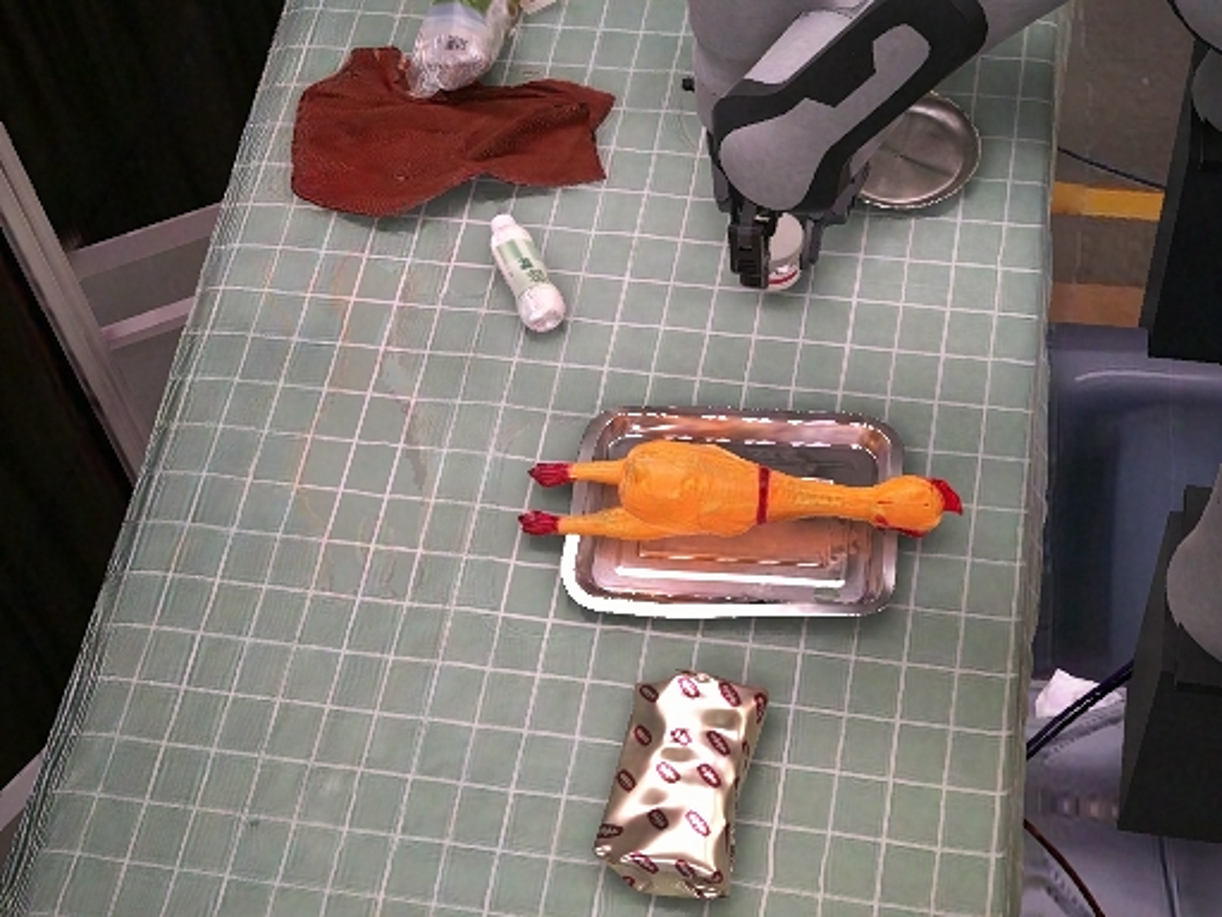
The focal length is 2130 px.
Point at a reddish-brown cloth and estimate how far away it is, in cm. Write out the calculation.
Pixel: (375, 132)
Endpoints: (296, 120), (598, 158)
Size in pixels = √((598 − 296)² + (158 − 120)²) = 304 px
Physical size ≈ 28.2 cm
Distance from the camera = focal length × physical size ÷ size in pixels = 2130 × 28.2 ÷ 304 = 197.6 cm
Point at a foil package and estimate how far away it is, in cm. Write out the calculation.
Pixel: (690, 762)
Endpoints: (656, 895), (701, 673)
Size in pixels = √((701 − 656)² + (895 − 673)²) = 227 px
Physical size ≈ 16.4 cm
Distance from the camera = focal length × physical size ÷ size in pixels = 2130 × 16.4 ÷ 227 = 153.9 cm
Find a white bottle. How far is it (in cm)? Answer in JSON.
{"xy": [547, 309], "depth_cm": 176.3}
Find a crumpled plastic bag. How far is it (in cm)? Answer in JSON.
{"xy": [442, 44], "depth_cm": 191.4}
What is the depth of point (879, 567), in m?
1.627
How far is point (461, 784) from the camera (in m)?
1.571
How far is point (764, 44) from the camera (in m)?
1.425
